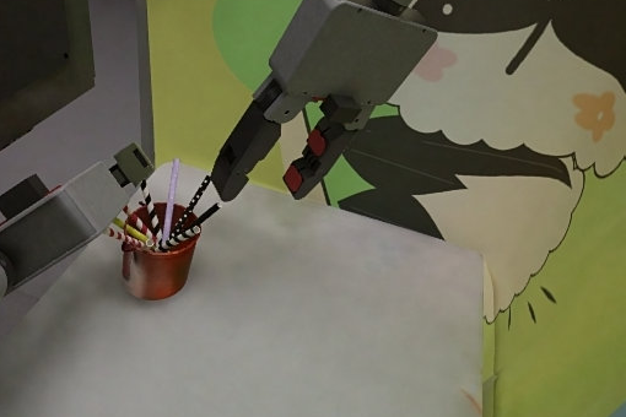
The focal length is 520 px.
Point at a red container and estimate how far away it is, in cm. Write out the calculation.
Pixel: (141, 276)
Edge pixels: (121, 275), (192, 259)
Span in pixels = sqrt((192 - 121)**2 + (275 - 259)**2) = 73 px
True span ~ 10.3 cm
Depth = focal length * true span / span in pixels = 520 * 10.3 / 73 = 73.4 cm
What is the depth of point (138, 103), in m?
2.529
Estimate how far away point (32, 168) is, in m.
2.061
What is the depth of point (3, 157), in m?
2.091
